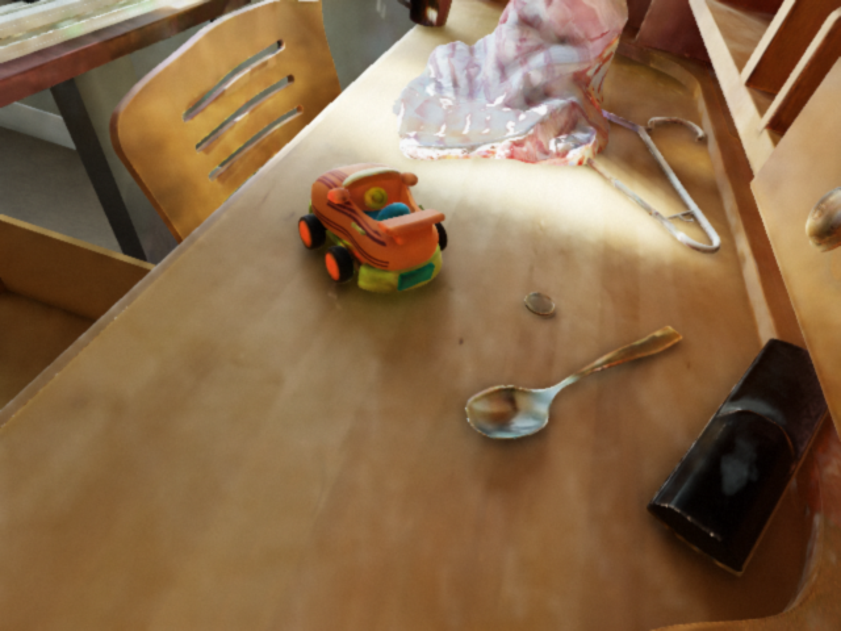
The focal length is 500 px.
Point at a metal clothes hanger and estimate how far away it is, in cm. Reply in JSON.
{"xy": [653, 121], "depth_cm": 67.6}
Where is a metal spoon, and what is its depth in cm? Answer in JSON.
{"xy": [527, 412], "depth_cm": 32.3}
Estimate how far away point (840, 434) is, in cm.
14.7
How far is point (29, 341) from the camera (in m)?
0.494
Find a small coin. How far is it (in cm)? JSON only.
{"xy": [542, 304], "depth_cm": 39.7}
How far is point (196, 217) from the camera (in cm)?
55.8
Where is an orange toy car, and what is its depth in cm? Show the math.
Pixel: (381, 195)
Opposite edges: (309, 212), (446, 242)
Span in the image = √((446 − 309)² + (242 − 212)²) = 140 px
Real span ≈ 11.4 cm
Depth = focal length × real span / span in the image = 500 × 11.4 / 140 = 40.7 cm
